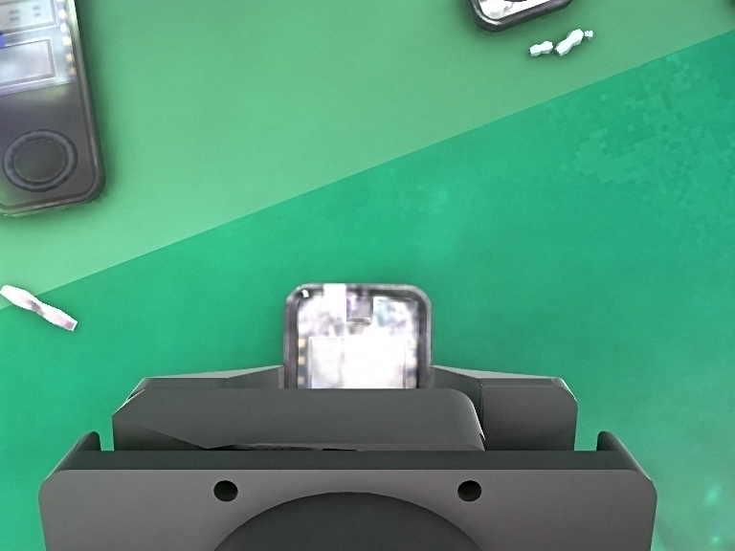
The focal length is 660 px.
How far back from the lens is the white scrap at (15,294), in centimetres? 25.8 cm.
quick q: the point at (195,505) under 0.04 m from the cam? No.
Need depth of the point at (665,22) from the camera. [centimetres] 27.0 cm.
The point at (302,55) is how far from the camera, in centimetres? 26.9 cm.
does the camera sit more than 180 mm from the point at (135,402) No.
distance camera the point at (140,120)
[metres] 0.267 m.
